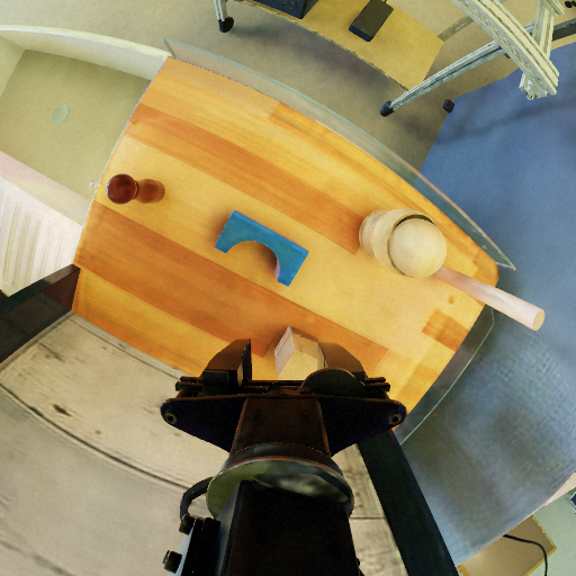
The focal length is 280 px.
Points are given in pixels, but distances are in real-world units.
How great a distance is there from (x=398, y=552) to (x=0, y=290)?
45.9 centimetres

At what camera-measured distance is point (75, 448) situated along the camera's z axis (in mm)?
114

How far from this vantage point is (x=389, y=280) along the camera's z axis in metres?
0.241

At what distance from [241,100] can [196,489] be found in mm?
245

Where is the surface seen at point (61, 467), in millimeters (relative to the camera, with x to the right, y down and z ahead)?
(-125, 99, 97)

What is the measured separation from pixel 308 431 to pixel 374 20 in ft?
2.497

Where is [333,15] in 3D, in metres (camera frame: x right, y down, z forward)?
(0.107, -0.642, 0.436)

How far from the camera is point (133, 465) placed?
0.131 m

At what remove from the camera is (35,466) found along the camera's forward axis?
85 millimetres

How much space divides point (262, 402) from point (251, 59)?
0.845m

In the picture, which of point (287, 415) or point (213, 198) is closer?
point (287, 415)

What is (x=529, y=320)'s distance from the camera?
13.3 centimetres

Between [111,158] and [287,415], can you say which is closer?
[287,415]

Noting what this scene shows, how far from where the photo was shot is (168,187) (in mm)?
199

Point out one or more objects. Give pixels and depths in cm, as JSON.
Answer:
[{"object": "small block", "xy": [290, 330], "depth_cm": 23.4}, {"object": "wooden egg cup", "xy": [378, 232], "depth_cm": 18.3}, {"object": "blue arch", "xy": [241, 232], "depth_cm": 18.7}, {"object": "dark red wooden skittle", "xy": [118, 194], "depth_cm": 13.1}, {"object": "white cylindrical rod", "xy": [502, 298], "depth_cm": 16.0}]

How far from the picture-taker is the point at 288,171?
0.206 metres

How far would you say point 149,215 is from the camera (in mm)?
203

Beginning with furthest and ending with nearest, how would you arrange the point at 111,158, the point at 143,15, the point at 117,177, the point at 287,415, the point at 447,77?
1. the point at 143,15
2. the point at 447,77
3. the point at 111,158
4. the point at 117,177
5. the point at 287,415
